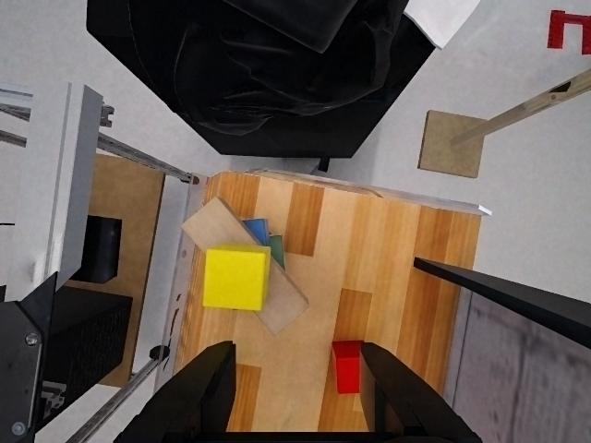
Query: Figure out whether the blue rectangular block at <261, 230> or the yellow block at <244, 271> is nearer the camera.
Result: The yellow block
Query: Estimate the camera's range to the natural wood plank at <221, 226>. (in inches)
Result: 6.0 in
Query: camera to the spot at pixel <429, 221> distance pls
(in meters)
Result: 0.228 m
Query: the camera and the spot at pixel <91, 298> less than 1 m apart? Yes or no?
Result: Yes
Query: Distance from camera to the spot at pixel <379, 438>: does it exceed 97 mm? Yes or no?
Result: No
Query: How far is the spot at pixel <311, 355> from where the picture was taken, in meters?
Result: 0.227 m
